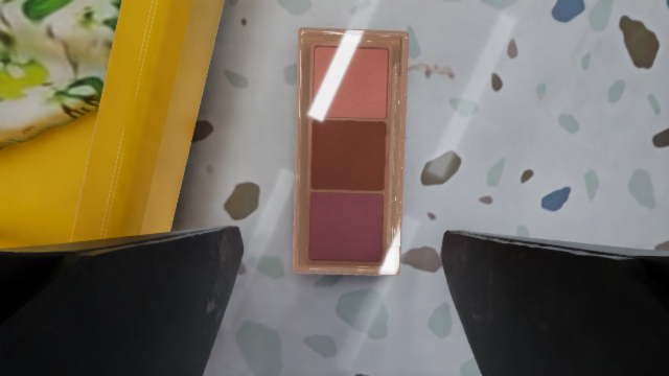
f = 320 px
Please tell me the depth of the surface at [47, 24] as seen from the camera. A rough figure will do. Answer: around 11 cm
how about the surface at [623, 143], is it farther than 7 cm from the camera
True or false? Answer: true
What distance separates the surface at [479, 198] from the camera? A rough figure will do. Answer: around 15 cm
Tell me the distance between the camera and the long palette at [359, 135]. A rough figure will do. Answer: around 13 cm
